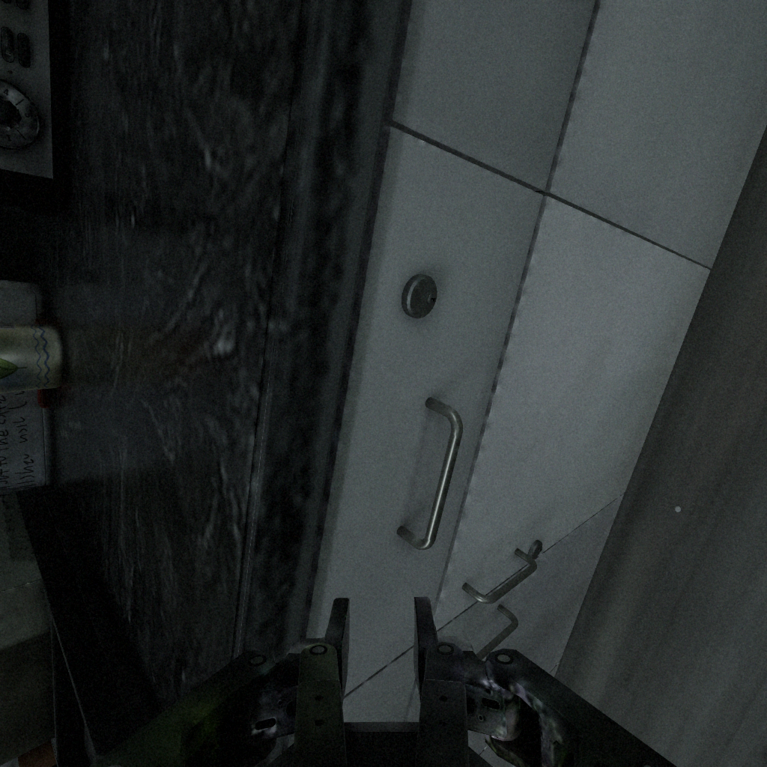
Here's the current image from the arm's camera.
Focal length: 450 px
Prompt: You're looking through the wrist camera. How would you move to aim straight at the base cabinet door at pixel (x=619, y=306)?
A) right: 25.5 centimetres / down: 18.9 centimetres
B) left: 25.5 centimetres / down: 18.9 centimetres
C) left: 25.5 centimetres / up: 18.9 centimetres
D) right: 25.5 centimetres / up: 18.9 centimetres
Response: D

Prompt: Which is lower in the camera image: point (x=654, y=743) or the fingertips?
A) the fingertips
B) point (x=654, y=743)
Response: B

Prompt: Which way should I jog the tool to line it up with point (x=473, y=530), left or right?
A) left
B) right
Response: B

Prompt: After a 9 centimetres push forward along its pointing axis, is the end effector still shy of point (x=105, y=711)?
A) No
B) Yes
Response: B

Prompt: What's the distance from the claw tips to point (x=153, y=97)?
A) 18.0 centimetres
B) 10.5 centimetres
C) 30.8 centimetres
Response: C

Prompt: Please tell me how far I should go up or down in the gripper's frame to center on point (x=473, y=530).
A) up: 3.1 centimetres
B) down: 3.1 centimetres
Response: B

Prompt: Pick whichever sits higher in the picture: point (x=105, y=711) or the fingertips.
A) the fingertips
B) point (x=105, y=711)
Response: A

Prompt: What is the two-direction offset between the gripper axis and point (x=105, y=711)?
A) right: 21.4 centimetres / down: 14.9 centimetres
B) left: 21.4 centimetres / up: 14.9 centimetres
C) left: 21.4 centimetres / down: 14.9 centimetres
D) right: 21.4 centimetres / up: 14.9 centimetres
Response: C

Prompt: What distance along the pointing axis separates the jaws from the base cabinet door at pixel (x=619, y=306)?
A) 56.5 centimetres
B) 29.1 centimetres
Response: B

